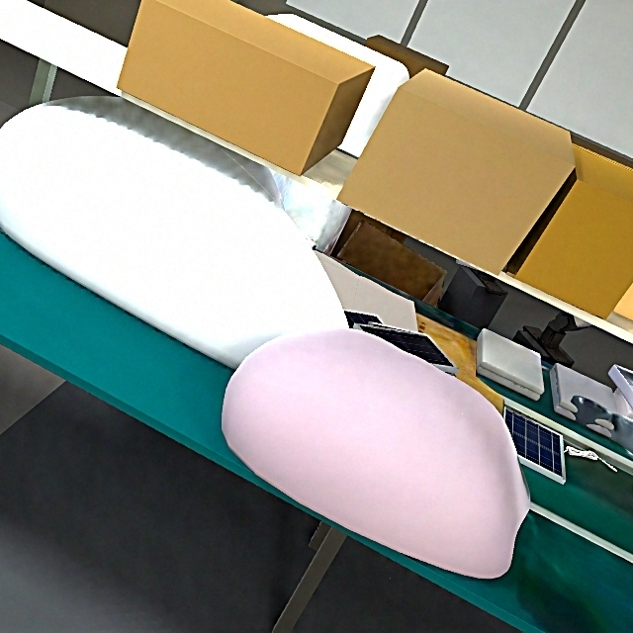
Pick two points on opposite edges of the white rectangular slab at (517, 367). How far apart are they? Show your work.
Actual size ≈ 19.7 cm
Opposite edges: (476, 348), (542, 379)
Apparent size = √((542 - 476)² + (379 - 348)²) = 73 px
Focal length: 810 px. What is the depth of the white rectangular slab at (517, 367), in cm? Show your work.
Depth = focal length · actual size / apparent size = 810 · 19.7 / 73 = 218.6 cm
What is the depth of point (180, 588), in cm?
221.7
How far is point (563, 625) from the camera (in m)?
1.49
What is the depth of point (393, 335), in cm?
203.8
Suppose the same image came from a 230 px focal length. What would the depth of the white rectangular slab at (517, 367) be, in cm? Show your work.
Depth = focal length · actual size / apparent size = 230 · 19.7 / 73 = 62.1 cm
